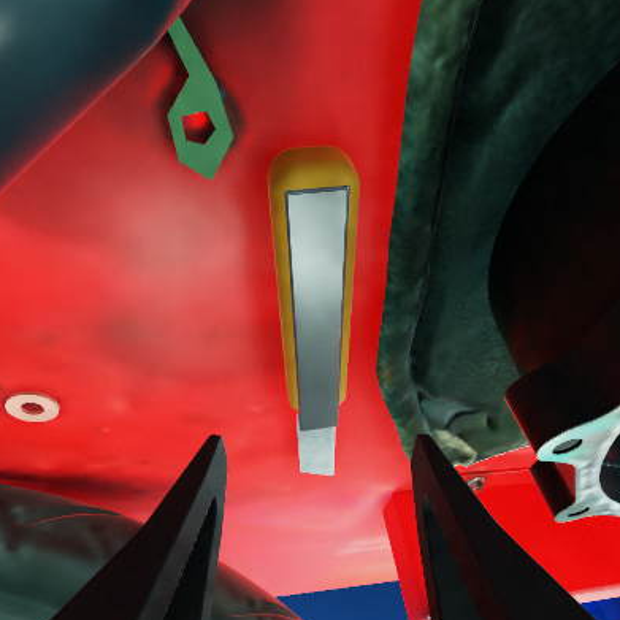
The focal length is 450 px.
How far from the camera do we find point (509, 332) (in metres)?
0.134

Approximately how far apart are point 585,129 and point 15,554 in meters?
0.236

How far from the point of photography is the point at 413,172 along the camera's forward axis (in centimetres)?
11.7

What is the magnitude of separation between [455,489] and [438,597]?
0.028 m

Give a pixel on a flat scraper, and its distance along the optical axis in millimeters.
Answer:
[324, 194], 115 millimeters

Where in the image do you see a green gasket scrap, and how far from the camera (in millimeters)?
(203, 97), 109 millimeters

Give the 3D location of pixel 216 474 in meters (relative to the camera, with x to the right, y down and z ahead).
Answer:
(-0.023, 0.041, 0.107)

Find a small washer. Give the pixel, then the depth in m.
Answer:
[13,403], 0.172 m

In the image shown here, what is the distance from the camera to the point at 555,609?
6.4 centimetres

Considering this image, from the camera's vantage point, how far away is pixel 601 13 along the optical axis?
107 mm

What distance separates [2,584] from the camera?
16.2 centimetres

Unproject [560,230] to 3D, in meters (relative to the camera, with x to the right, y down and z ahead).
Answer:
(0.060, -0.019, 0.108)

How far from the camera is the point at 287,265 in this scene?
0.426ft

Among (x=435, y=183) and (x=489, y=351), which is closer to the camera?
(x=435, y=183)

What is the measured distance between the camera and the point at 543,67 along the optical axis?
113mm

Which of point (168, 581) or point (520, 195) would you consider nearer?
point (168, 581)

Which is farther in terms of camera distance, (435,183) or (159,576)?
(435,183)

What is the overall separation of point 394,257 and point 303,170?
1.60 inches

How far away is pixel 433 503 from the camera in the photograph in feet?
0.318

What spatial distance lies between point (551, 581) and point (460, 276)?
10.0cm
